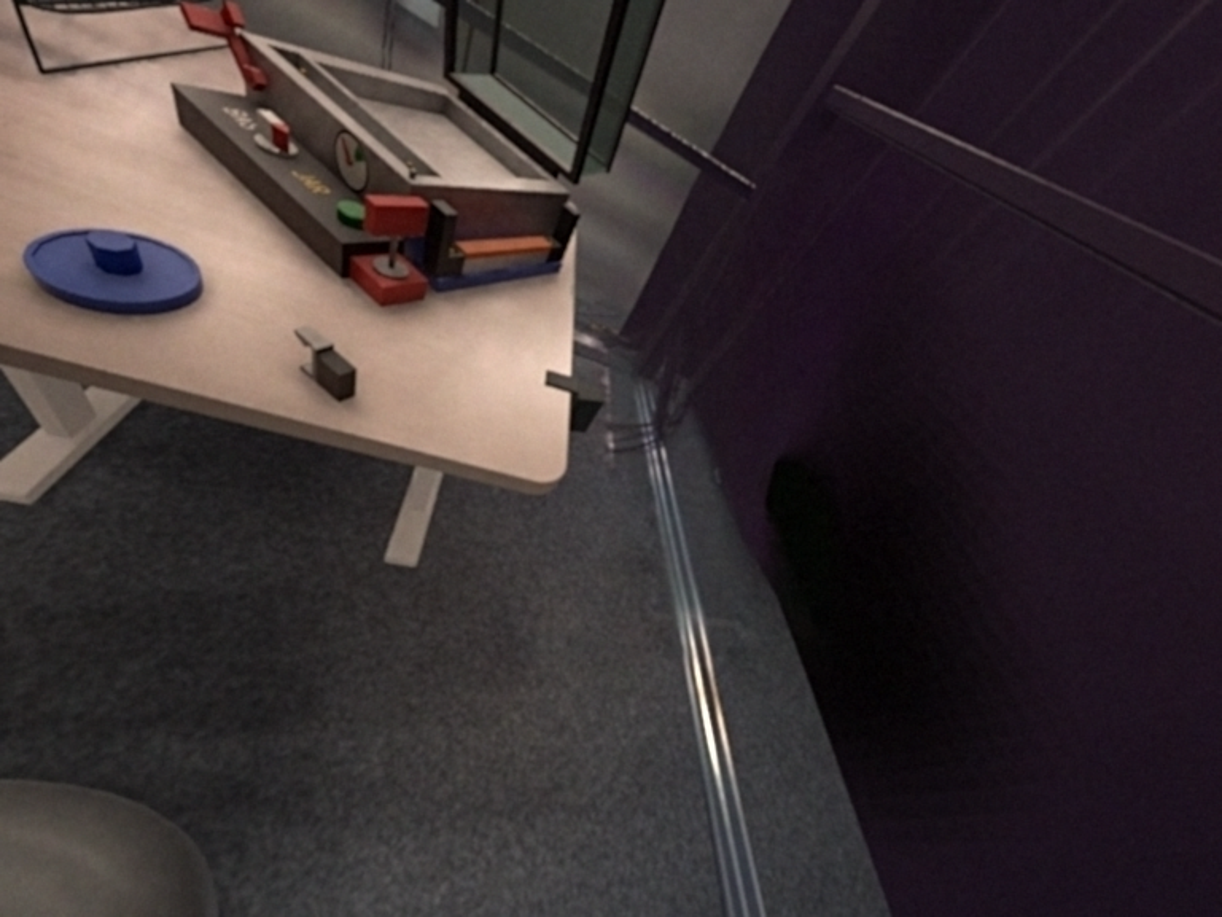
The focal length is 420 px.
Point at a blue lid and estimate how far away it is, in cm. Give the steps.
Position in the image: (139, 282)
Edges: (110, 315), (116, 231)
Size in the image = √((116 - 110)² + (315 - 231)²) = 84 px
Actual size ≈ 5.1 cm
Depth = focal length · actual size / size in the image = 420 · 5.1 / 84 = 25.5 cm
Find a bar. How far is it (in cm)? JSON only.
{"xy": [465, 252], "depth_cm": 38.0}
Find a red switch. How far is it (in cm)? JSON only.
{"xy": [403, 212], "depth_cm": 30.7}
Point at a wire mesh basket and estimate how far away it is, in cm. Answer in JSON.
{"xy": [148, 3], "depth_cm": 38.9}
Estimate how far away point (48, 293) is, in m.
0.230
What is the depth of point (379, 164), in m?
0.334
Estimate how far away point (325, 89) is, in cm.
38.2
